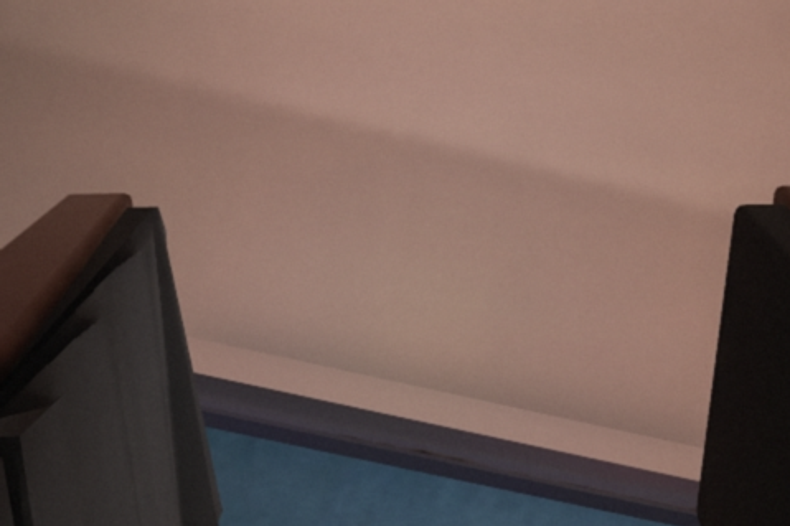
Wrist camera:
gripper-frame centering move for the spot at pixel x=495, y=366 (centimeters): 0.8 to the right / 2.9 down
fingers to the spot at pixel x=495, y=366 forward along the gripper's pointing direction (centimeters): 5.5
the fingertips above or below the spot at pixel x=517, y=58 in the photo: below
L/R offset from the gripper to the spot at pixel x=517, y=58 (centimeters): 1.1 to the right
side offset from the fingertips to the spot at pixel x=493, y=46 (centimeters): 0.8 to the right
